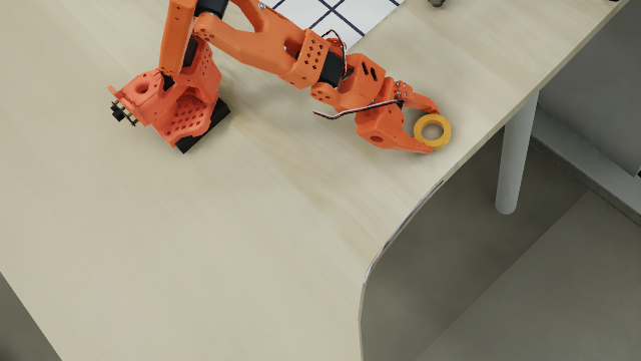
The extra depth of the spot at (5, 53) over the orange circle at (417, 133) is 167mm.
Looking at the spot at (411, 9) and the spot at (487, 293), the camera sits closer to the spot at (411, 9).
The spot at (96, 308) has a depth from the camera of 828mm.
Comparing the spot at (530, 323) and the spot at (258, 270), the more distant object is the spot at (530, 323).
From the orange circle at (417, 133) to the spot at (487, 293) it is 758mm.
In this image, the depth of the spot at (517, 28) is roughly 882mm.
